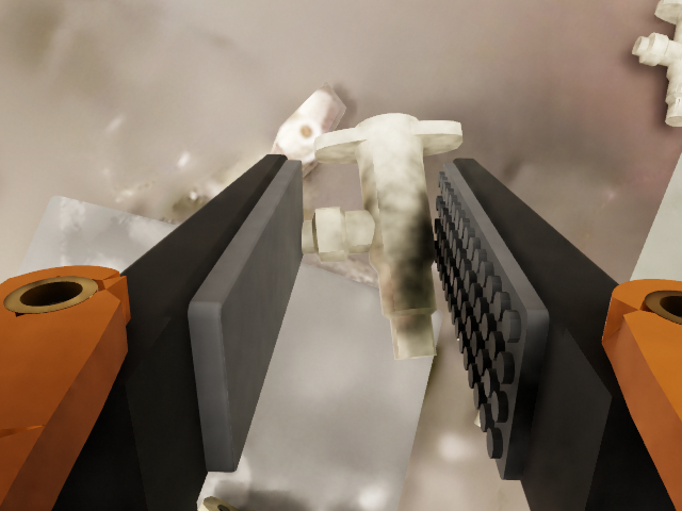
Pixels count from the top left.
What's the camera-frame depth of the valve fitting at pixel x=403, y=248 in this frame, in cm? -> 10.4 cm
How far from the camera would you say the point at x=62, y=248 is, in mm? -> 162 mm
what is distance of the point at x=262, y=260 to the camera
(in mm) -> 69 mm
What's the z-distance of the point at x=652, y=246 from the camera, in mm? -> 998 mm
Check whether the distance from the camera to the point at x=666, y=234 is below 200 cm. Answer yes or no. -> yes
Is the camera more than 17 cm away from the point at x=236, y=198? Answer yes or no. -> no
